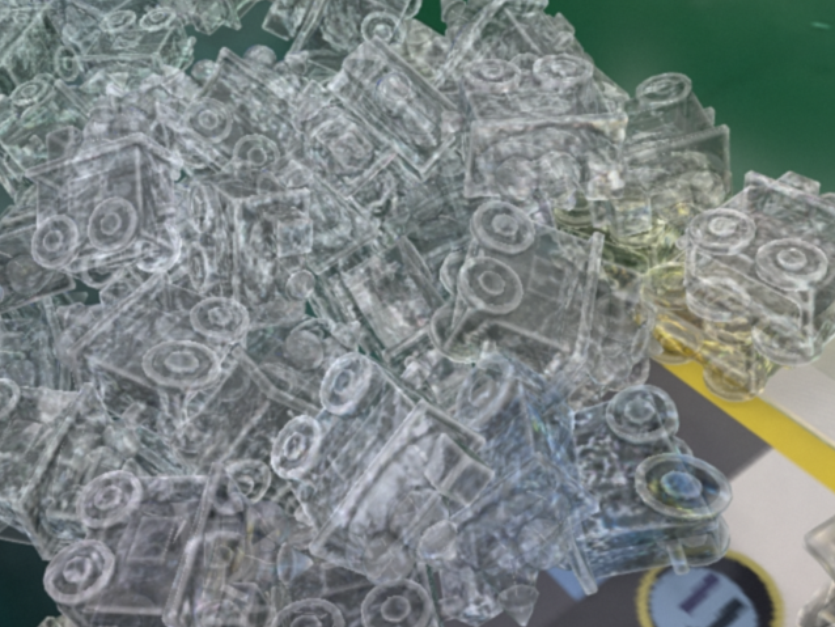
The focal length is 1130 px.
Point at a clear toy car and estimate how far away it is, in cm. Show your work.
Position in the image: (149, 359)
Endpoints: (101, 400), (181, 287)
Span in pixels = √((181 - 101)² + (400 - 287)²) = 138 px
Real span ≈ 5.1 cm
Depth = focal length × real span / span in pixels = 1130 × 5.1 / 138 = 41.8 cm
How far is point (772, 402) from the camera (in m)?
0.395
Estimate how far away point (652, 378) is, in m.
0.415
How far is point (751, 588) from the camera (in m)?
0.348
